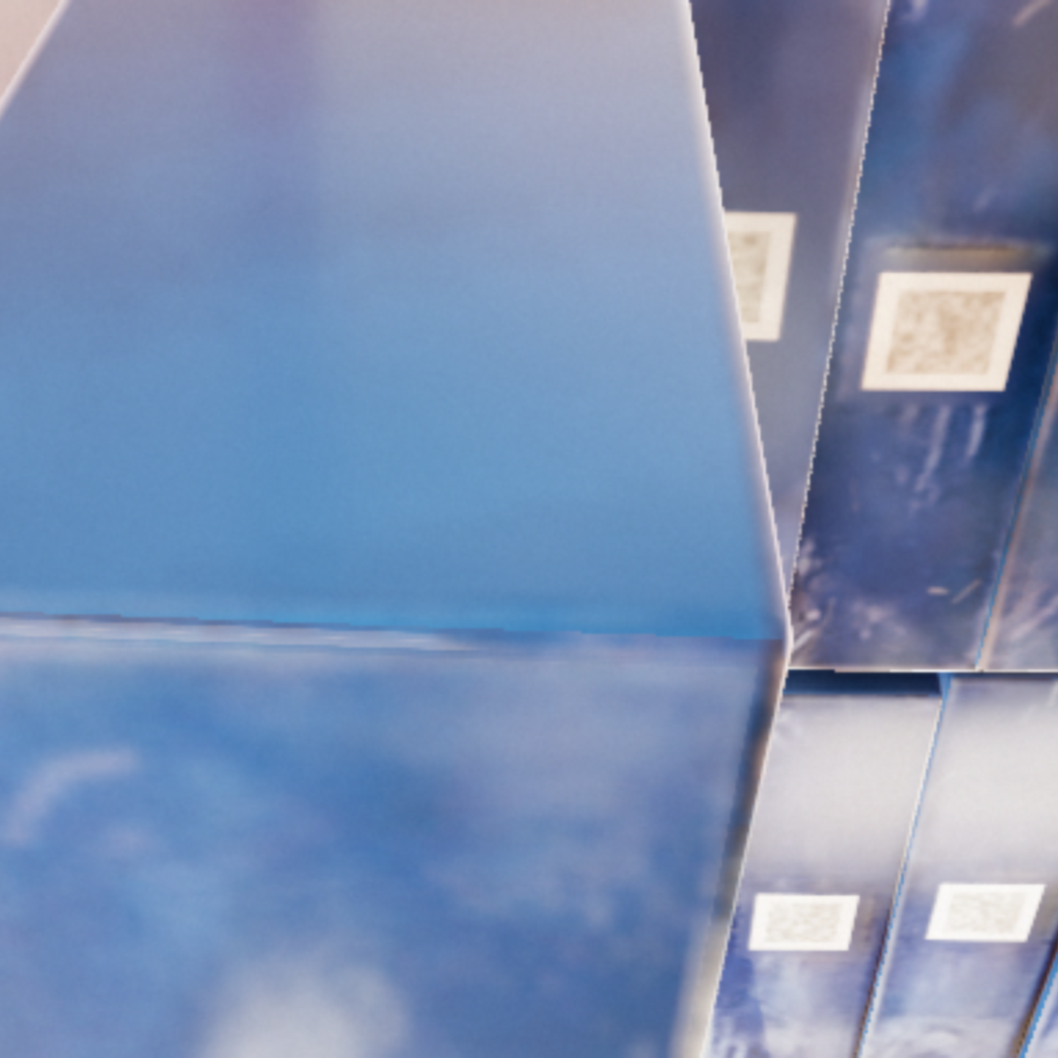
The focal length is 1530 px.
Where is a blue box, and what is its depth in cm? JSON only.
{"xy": [883, 538], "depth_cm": 17.6}
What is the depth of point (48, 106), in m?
0.055
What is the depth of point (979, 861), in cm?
21.8
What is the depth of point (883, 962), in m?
0.236
